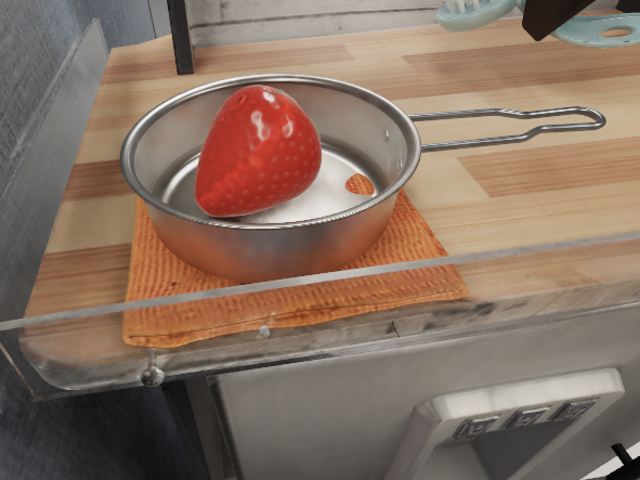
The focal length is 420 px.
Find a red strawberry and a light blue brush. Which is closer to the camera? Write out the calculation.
Red strawberry: pixel (261, 164), depth ≈ 12.9 cm
Light blue brush: pixel (473, 7), depth ≈ 21.1 cm
Comparison: 12.9 < 21.1
Closer: red strawberry
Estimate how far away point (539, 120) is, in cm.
20.8
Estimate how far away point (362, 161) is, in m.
0.171
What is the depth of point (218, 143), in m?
0.131
